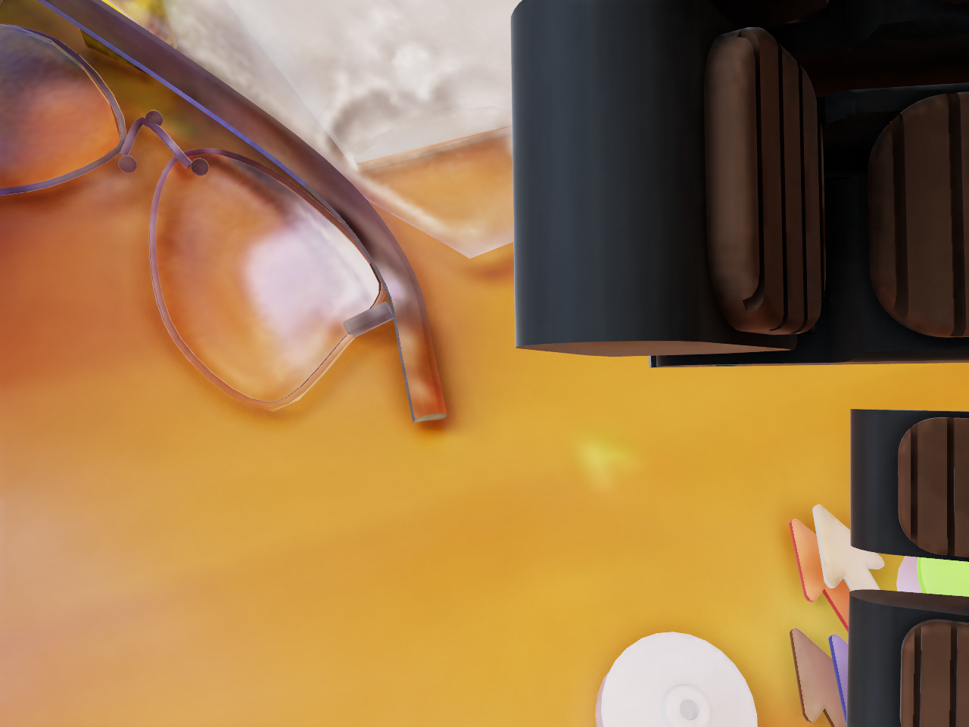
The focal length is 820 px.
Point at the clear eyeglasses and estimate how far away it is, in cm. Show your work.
Position in the image: (227, 237)
Opposite edges: (155, 297), (297, 136)
Span in pixels = sqrt((297 - 155)**2 + (297 - 136)**2) = 215 px
True span ~ 4.3 cm
Depth = focal length * true span / span in pixels = 820 * 4.3 / 215 = 16.4 cm
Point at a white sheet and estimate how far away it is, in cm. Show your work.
Position in the image: (387, 147)
Opposite edges: (355, 156), (488, 120)
Span in pixels = sqrt((488 - 355)**2 + (156 - 120)**2) = 138 px
True span ~ 3.3 cm
Depth = focal length * true span / span in pixels = 820 * 3.3 / 138 = 19.6 cm
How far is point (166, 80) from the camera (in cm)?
15.5
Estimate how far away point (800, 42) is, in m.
0.06
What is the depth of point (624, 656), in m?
0.13
